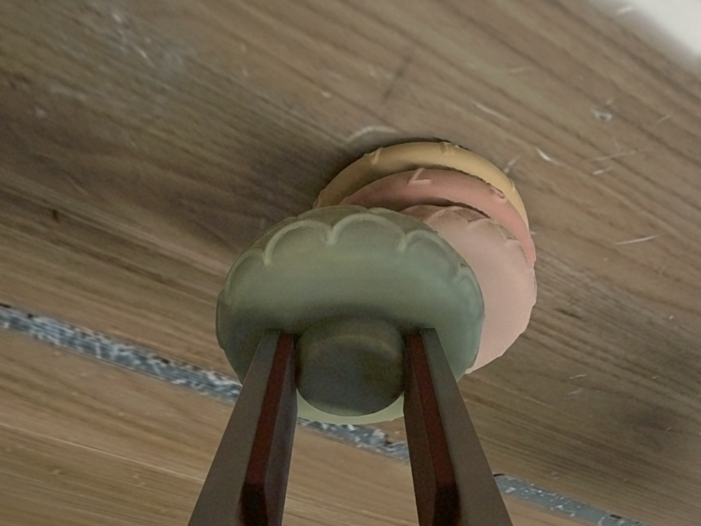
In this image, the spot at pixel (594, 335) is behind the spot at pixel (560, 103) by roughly seven centimetres.
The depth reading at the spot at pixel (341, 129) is eighteen centimetres.
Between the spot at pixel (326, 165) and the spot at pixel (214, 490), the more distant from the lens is the spot at pixel (326, 165).
